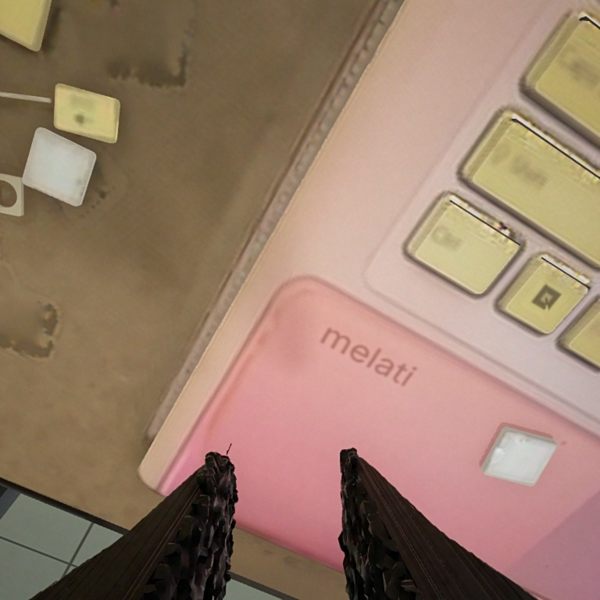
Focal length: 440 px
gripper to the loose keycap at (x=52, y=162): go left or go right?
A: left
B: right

A

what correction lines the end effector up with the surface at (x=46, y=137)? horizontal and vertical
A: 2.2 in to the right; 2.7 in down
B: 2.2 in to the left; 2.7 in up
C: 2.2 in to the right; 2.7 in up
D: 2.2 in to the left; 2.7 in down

B

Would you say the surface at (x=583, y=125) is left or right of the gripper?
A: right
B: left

A

